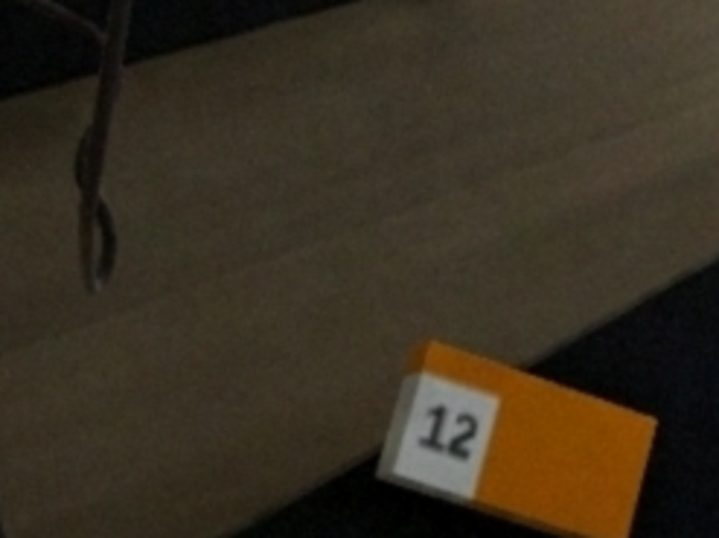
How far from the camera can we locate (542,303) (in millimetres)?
1211

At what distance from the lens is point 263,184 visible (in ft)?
3.851

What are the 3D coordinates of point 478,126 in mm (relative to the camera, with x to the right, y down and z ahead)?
(73, -88, 1218)

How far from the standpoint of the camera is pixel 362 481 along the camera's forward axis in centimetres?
73.9

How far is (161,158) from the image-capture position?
1159 millimetres

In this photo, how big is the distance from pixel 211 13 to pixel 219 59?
0.407ft

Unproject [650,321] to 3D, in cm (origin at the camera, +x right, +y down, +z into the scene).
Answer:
(11.6, 2.1, 78.2)

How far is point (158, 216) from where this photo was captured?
1153 mm

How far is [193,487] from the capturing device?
3.718 feet

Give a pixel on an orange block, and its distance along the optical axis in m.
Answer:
(548, 475), 0.736 m

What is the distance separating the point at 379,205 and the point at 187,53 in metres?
0.143

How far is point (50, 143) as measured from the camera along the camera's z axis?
1143 mm

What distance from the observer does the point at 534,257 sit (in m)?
1.215

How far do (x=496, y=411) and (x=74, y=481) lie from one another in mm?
439
